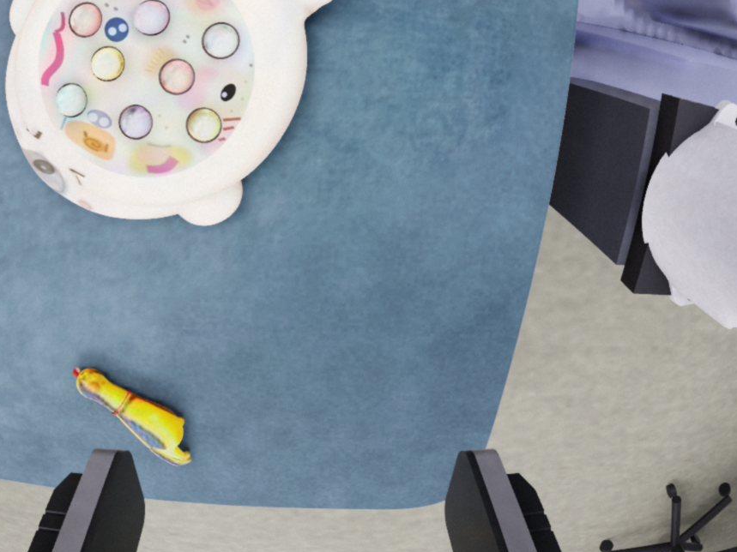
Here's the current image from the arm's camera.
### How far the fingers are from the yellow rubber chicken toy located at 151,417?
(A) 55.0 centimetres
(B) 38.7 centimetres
B

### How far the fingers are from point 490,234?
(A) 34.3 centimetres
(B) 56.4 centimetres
A

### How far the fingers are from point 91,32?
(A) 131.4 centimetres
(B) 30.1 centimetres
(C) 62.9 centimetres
B

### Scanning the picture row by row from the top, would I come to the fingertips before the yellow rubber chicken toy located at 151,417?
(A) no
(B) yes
A

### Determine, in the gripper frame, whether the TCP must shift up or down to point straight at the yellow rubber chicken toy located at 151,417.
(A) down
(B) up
A

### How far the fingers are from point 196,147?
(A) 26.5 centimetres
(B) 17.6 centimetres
A

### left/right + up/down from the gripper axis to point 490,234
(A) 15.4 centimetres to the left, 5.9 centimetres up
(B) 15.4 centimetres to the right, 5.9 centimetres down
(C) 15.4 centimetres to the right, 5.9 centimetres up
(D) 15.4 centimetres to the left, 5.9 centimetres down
B

